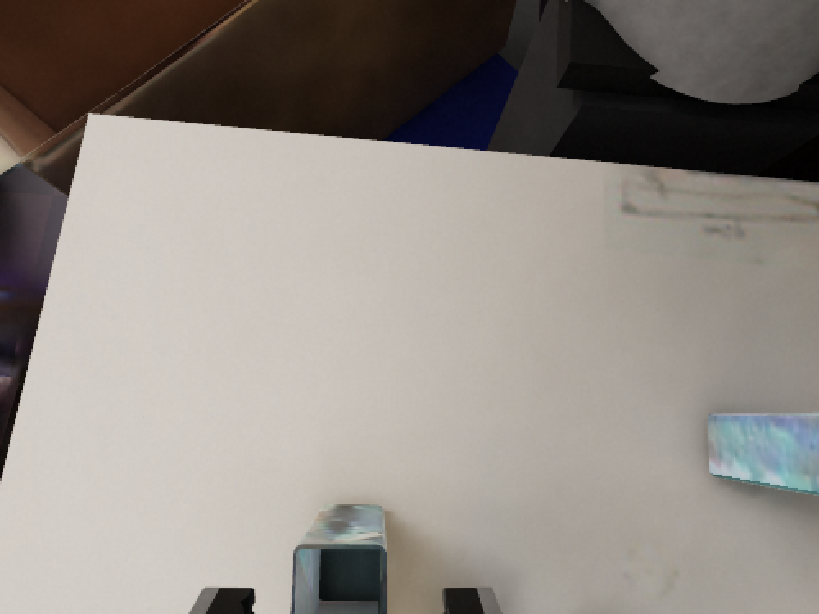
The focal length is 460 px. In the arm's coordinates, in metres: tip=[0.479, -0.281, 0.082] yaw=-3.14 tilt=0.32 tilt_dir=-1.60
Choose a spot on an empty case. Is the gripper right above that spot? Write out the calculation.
Empty case: at (346, 608)
Spot straight below the gripper: (358, 543)
Gap right in the picture ≈ -0.005 m
Gap up in the picture ≈ -0.024 m
Picture right, in the arm's axes = (cos(yaw), sin(yaw)) = (cos(-3.14), sin(-3.14)) = (-1.000, -0.002)
Picture up, in the arm's axes = (-sin(yaw), cos(yaw)) = (0.002, -1.000)
Move = gap right × picture right + gap up × picture up = -0.005 × (-1.000, -0.002) + (-0.024) × (0.002, -1.000) = (0.005, 0.024) m
New position = tip + move = (0.479, -0.281) + (0.005, 0.024) = (0.484, -0.257) m
Length of the move = √(0.005² + 0.024²) = 0.025 m
Lined up (within 0.02 m)? 0.025 ≥ 0.02, so no
